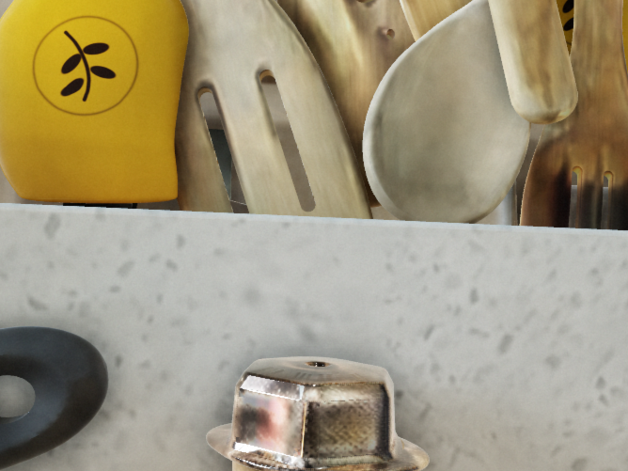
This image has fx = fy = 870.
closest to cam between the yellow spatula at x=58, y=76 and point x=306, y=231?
Point x=306, y=231
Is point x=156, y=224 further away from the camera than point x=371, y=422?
Yes
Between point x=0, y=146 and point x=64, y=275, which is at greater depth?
Point x=0, y=146
